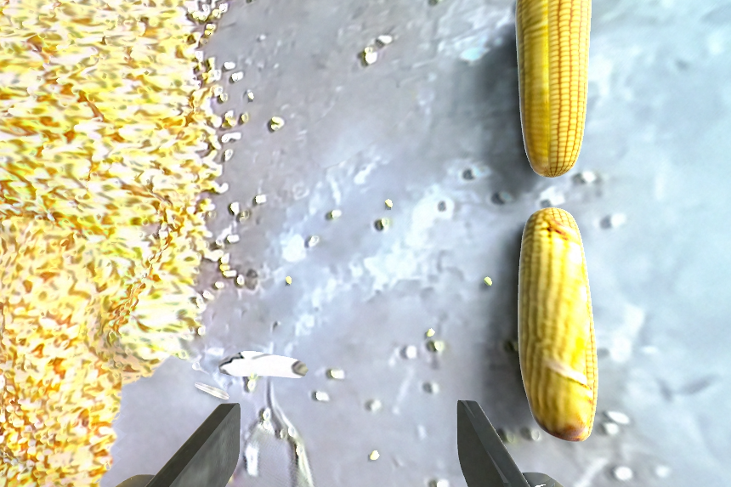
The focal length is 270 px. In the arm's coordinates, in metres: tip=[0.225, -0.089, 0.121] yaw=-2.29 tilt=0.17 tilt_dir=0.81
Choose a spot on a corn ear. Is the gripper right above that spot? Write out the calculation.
Corn ear: pixel (554, 1)
Spot straight below the gripper: (395, 298)
Gap right in the image: about 0.141 m
Gap up in the image: about 0.263 m
Image right, in the arm's axes = (cos(yaw), sin(yaw)) = (cos(-2.29), sin(-2.29)) = (-0.659, -0.752)
Image up, in the arm's axes = (-sin(yaw), cos(yaw)) = (0.752, -0.659)
Move = gap right * image right + gap up * image up = 0.141 * (-0.659, -0.752) + 0.263 * (0.752, -0.659) = (0.105, -0.279) m
Goal = tip + move = (0.225, -0.089) + (0.105, -0.279) = (0.330, -0.368) m
Length of the move = sqrt(0.105^2 + (-0.279)^2) = 0.298 m
Lined up (within 0.02 m)? 0.298 >= 0.02, so no
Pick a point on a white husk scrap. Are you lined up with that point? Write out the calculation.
White husk scrap: pixel (238, 364)
Spot straight below the gripper: (395, 298)
Gap right in the image: about -0.183 m
Gap up in the image: about -0.081 m
Image right, in the arm's axes = (cos(yaw), sin(yaw)) = (cos(-2.29), sin(-2.29)) = (-0.659, -0.752)
Image up, in the arm's axes = (-sin(yaw), cos(yaw)) = (0.752, -0.659)
Move = gap right * image right + gap up * image up = -0.183 * (-0.659, -0.752) + (-0.081) * (0.752, -0.659) = (0.060, 0.191) m
Goal = tip + move = (0.225, -0.089) + (0.060, 0.191) = (0.285, 0.102) m
Length of the move = sqrt(0.060^2 + 0.191^2) = 0.200 m
Lined up (within 0.02 m)? 0.200 >= 0.02, so no
